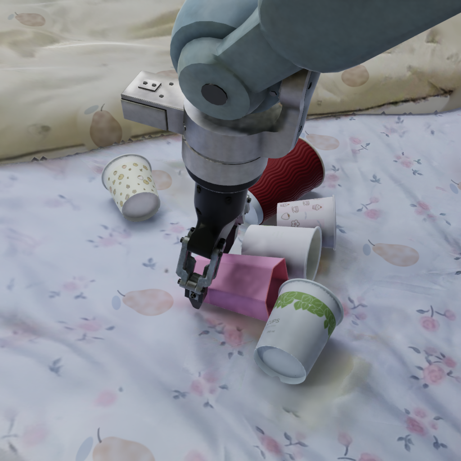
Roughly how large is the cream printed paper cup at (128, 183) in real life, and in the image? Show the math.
Real size ≈ 9.2 cm
Edges: (121, 154), (138, 221)
Size in pixels = √((138 − 121)² + (221 − 154)²) = 69 px
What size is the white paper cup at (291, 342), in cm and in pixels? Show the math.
Real size ≈ 10.0 cm
Edges: (276, 375), (320, 284)
Size in pixels = √((320 − 276)² + (375 − 284)²) = 101 px
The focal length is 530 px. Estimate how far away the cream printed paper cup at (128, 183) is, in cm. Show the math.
Distance from the camera = focal length × real size ÷ size in pixels = 530 × 9.2 ÷ 69 = 70.7 cm
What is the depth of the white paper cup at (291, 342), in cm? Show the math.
Distance from the camera = focal length × real size ÷ size in pixels = 530 × 10.0 ÷ 101 = 52.5 cm
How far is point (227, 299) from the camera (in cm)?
56.8
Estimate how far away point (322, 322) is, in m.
0.51
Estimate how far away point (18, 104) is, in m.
0.80
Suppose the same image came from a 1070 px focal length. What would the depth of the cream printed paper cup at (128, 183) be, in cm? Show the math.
Distance from the camera = focal length × real size ÷ size in pixels = 1070 × 9.2 ÷ 69 = 142.7 cm
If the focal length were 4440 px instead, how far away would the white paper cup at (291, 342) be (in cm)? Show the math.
Distance from the camera = focal length × real size ÷ size in pixels = 4440 × 10.0 ÷ 101 = 439.6 cm
